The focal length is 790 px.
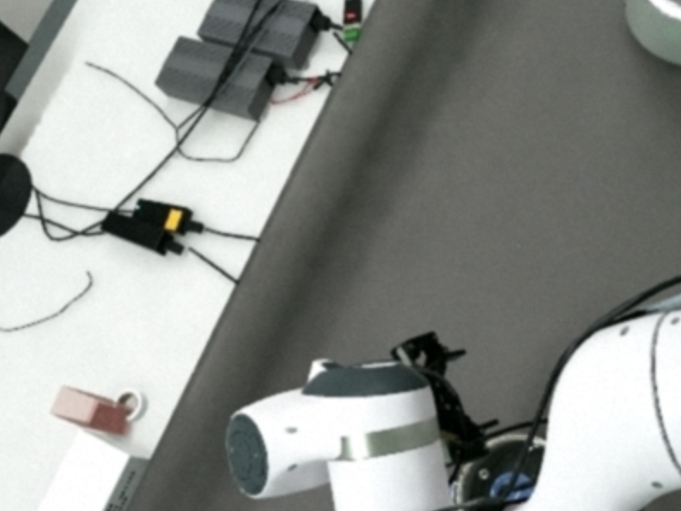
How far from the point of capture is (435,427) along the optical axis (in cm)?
64.0

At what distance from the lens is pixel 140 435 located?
1.405 m

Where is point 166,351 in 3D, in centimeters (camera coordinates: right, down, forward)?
(-31.0, 17.2, 144.5)

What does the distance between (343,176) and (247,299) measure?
277mm

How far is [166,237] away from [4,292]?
379 mm

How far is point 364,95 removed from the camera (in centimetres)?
147.0

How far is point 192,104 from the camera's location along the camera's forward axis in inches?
63.74

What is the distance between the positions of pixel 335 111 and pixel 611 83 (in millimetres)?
494

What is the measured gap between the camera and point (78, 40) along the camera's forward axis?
1.790 meters

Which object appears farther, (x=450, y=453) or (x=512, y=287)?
(x=512, y=287)

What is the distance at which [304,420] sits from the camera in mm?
639

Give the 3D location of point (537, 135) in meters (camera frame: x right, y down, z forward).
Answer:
(0.332, -0.202, 1.324)

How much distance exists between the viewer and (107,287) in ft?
5.042

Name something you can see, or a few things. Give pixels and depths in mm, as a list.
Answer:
- red box (69, 406): 1380 mm

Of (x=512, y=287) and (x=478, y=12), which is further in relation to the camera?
(x=478, y=12)

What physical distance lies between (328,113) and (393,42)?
181mm

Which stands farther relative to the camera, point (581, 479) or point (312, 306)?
point (312, 306)

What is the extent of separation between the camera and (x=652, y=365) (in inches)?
18.03
